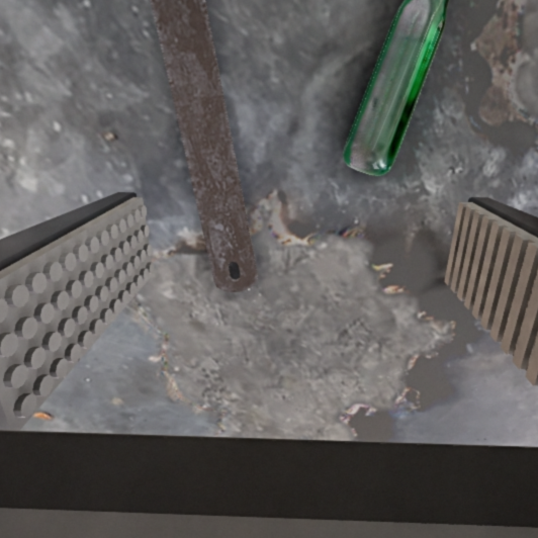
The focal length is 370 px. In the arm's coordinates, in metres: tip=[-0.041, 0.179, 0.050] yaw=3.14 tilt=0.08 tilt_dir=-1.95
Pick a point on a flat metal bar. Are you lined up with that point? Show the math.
Flat metal bar: at (180, 51)
Where the gripper would land: (292, 186)
Gap right in the picture ≈ -0.054 m
Gap up in the picture ≈ 0.063 m
Picture right, in the arm's axes = (cos(yaw), sin(yaw)) = (cos(3.14), sin(3.14)) = (-1.000, 0.002)
Picture up, in the arm's axes = (-sin(yaw), cos(yaw)) = (-0.002, -1.000)
Move = gap right × picture right + gap up × picture up = -0.054 × (-1.000, 0.002) + 0.063 × (-0.002, -1.000) = (0.054, -0.063) m
New position = tip + move = (-0.041, 0.179) + (0.054, -0.063) = (0.013, 0.116) m
Length of the move = √(0.054² + (-0.063)²) = 0.083 m
Lined up (within 0.02 m)? 0.083 ≥ 0.02, so no
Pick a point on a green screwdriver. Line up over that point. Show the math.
Green screwdriver: at (385, 128)
Where the gripper would land: (292, 186)
Gap right in the picture ≈ 0.039 m
Gap up in the picture ≈ 0.029 m
Picture right, in the arm's axes = (cos(yaw), sin(yaw)) = (cos(3.14), sin(3.14)) = (-1.000, 0.002)
Picture up, in the arm's axes = (-sin(yaw), cos(yaw)) = (-0.002, -1.000)
Move = gap right × picture right + gap up × picture up = 0.039 × (-1.000, 0.002) + 0.029 × (-0.002, -1.000) = (-0.039, -0.029) m
New position = tip + move = (-0.041, 0.179) + (-0.039, -0.029) = (-0.080, 0.150) m
Length of the move = √((-0.039)² + (-0.029)²) = 0.049 m
Already lined up (within 0.02 m)? 0.049 ≥ 0.02, so no
